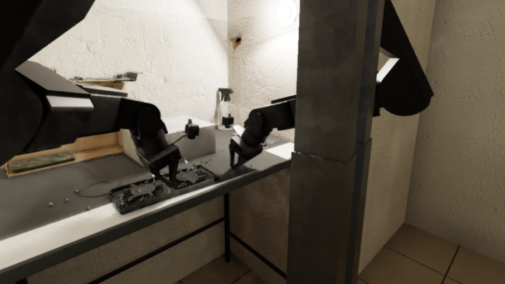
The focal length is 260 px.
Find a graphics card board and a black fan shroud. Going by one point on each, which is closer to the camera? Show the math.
Graphics card board: at (133, 76), depth ≈ 87.9 cm
Black fan shroud: at (144, 187), depth ≈ 61.1 cm
Compare the depths: 61.1 < 87.9
Closer to the camera: black fan shroud
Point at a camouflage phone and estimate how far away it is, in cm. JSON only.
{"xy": [22, 168], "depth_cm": 72.2}
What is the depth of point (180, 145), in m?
0.790
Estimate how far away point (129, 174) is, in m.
0.719
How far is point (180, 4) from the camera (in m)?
1.007
